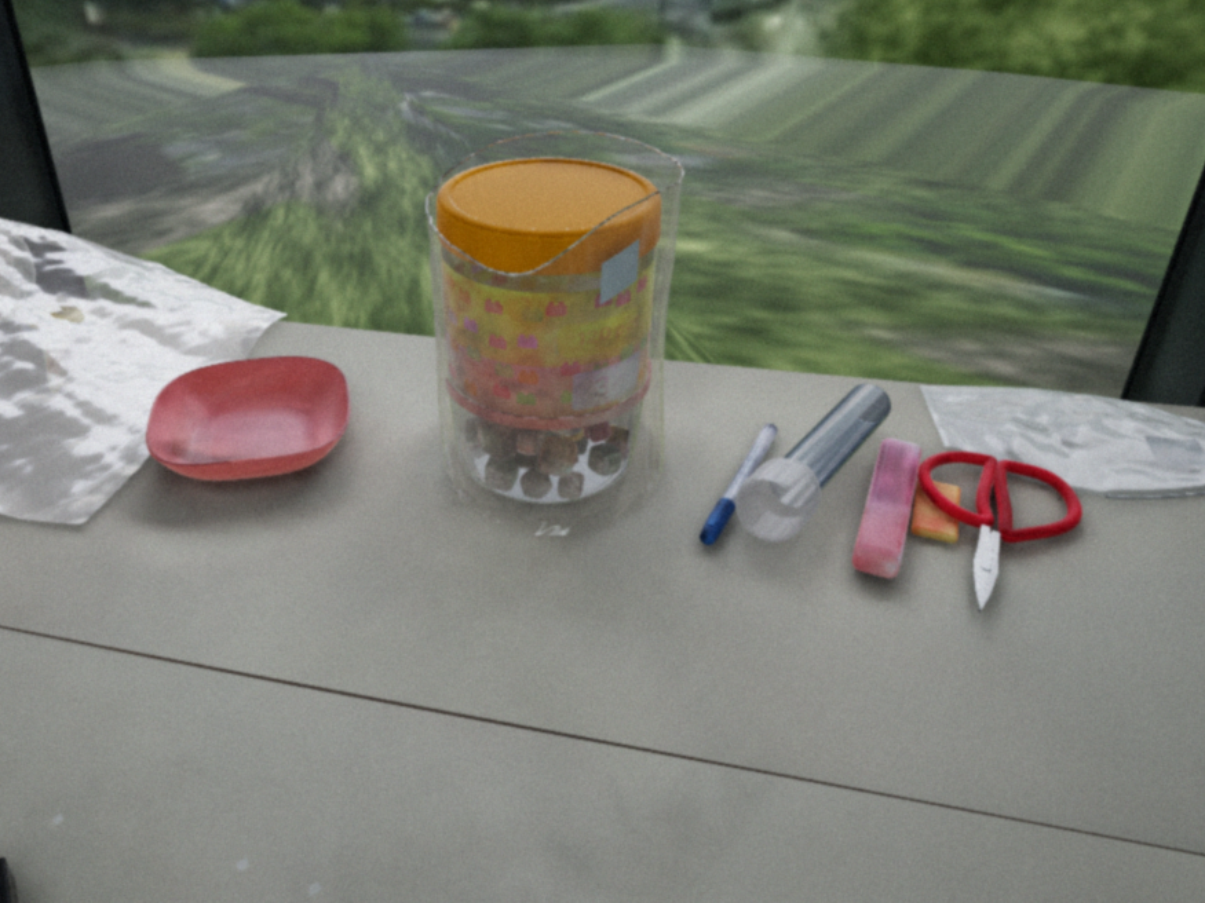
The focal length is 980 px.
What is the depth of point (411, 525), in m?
0.648
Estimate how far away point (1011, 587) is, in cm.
59.5
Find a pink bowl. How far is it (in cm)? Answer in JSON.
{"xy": [223, 431], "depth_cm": 73.8}
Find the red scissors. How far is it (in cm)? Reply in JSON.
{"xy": [989, 573], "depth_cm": 59.0}
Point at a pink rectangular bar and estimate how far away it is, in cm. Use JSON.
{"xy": [891, 530], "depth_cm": 60.9}
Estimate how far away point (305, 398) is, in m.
0.768
